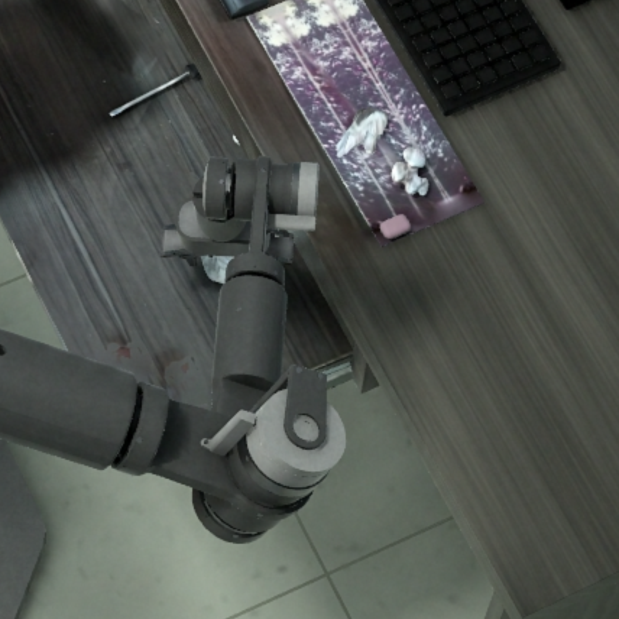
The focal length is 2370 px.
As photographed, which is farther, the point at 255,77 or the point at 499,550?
the point at 255,77

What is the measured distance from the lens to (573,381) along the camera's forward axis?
2343mm

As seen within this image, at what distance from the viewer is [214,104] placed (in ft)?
8.489

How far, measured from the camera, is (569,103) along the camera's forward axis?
248.1 cm

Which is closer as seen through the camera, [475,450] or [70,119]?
[475,450]

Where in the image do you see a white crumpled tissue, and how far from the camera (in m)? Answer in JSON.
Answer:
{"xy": [370, 119], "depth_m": 2.444}

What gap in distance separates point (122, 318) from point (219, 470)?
604 mm

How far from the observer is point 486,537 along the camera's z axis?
2269mm

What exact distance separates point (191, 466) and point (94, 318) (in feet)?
2.008

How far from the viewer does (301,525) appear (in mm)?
3199

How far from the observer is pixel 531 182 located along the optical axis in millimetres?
2438

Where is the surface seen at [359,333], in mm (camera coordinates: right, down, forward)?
(50, 24, 2367)

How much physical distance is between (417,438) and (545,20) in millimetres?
500

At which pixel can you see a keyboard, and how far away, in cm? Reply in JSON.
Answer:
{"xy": [438, 23], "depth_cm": 249.0}

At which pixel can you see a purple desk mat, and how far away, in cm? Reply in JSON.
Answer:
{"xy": [353, 60], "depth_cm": 248.9}

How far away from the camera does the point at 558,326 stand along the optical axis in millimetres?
2369

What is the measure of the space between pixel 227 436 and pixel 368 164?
0.625 meters

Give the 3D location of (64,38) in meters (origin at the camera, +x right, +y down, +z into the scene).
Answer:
(-0.271, -0.300, 2.615)

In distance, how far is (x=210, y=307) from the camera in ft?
8.143

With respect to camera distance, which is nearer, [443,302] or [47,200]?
[443,302]

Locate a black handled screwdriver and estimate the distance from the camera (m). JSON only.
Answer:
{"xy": [191, 70], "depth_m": 2.584}
